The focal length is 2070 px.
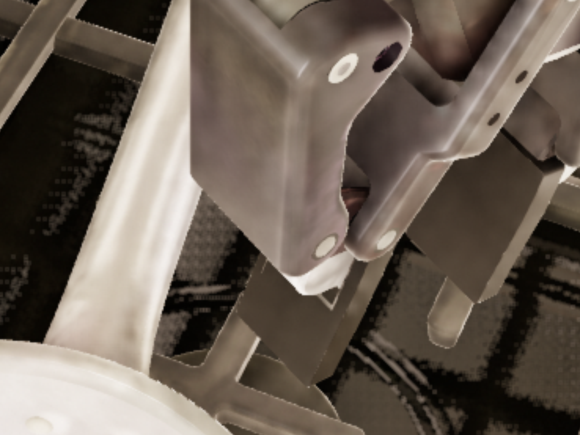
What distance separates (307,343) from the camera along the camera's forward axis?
384mm

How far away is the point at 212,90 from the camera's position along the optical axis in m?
0.32

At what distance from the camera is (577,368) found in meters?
0.64

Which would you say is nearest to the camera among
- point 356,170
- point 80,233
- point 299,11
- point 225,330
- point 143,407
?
point 299,11

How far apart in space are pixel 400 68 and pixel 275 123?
0.04 m

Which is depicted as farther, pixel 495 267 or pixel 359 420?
pixel 359 420

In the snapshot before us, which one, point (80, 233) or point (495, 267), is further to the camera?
point (80, 233)

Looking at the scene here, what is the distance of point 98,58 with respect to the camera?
0.63m

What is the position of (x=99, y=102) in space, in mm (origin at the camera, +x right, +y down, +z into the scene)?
(-64, -39, 701)

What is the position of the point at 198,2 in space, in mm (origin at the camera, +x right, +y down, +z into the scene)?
(-14, -32, 310)

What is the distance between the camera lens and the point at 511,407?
0.63m

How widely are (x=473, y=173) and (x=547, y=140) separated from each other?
0.02 meters

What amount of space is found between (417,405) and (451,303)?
67mm

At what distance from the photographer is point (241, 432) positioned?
0.59 meters

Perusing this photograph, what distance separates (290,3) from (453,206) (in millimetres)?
121

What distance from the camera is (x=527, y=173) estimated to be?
0.40m

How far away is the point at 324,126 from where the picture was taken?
312mm

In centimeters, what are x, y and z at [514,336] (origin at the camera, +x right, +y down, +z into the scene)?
(7.0, 3.7, 64.6)

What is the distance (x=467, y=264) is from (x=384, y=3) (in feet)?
0.38

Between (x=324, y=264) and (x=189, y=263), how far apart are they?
306 millimetres

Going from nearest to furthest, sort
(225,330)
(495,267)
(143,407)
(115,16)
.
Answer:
(495,267), (143,407), (225,330), (115,16)

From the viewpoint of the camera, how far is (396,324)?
649mm

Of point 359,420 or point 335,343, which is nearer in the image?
point 335,343
